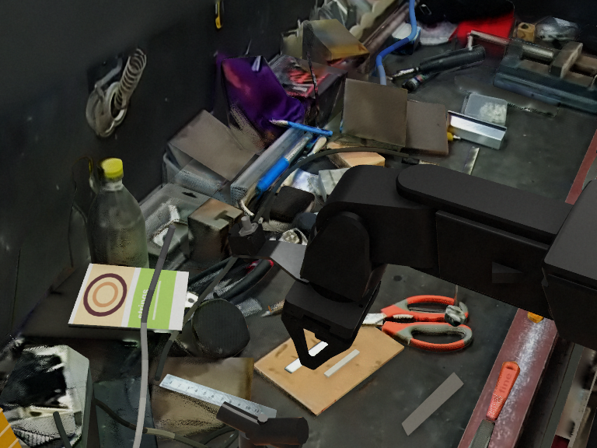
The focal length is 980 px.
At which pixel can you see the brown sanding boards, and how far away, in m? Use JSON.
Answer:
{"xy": [400, 125], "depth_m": 1.433}

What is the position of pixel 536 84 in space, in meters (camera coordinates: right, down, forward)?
(0.387, -0.227, 1.589)

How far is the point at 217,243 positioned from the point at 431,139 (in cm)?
41.5

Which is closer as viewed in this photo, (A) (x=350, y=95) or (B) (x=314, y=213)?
(B) (x=314, y=213)

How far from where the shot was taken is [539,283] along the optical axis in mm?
705

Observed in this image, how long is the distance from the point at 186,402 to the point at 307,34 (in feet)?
2.412

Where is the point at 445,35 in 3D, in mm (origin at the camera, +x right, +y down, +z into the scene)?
(261, -333, 1730)

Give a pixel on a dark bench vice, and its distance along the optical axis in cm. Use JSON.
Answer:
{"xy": [577, 75], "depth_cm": 158.2}

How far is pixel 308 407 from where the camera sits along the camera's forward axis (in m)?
1.042

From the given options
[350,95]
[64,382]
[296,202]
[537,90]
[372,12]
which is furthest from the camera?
[372,12]

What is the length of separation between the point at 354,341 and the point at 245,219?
0.314m

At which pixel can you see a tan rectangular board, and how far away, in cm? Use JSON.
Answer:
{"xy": [302, 384], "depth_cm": 106.8}

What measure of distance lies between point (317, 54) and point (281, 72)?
87 millimetres

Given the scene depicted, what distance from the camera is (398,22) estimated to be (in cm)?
168.9

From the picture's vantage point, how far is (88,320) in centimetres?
105.2

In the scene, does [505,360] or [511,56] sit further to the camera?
[511,56]

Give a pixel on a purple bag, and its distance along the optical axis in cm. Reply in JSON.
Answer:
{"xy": [249, 81], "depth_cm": 138.3}

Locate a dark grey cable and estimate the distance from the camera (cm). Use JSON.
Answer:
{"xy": [326, 152], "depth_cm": 137.6}

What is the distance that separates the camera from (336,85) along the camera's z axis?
4.853 ft

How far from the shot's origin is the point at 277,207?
4.196 feet

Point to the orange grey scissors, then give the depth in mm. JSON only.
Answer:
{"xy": [399, 312], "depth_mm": 1155}

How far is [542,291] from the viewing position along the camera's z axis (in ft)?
2.318

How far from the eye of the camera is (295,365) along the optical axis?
1086 mm
